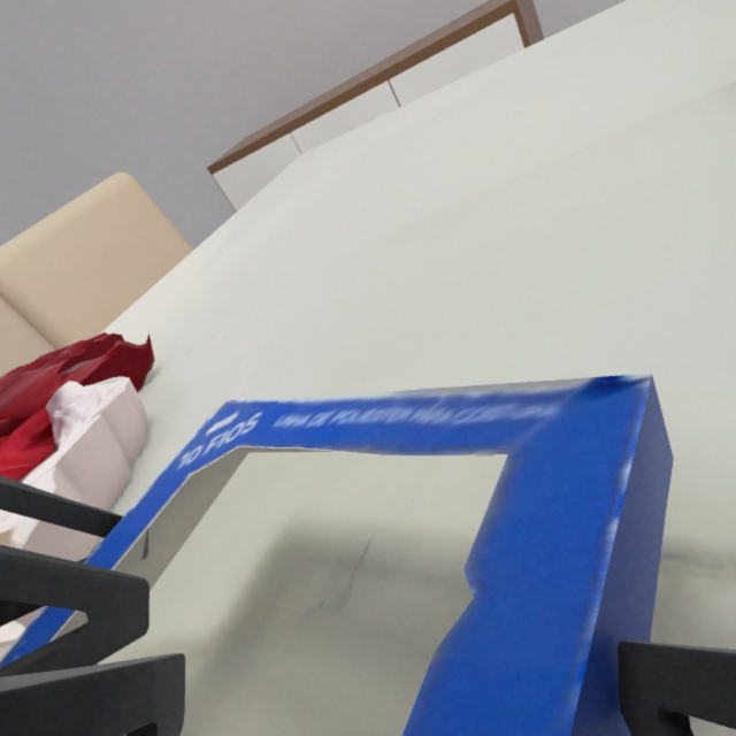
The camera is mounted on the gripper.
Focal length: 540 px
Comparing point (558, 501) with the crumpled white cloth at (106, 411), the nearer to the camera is point (558, 501).
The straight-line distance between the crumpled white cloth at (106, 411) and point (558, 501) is 400 millimeters.
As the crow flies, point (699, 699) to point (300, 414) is 162 millimeters.
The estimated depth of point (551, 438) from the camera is 147 millimeters.
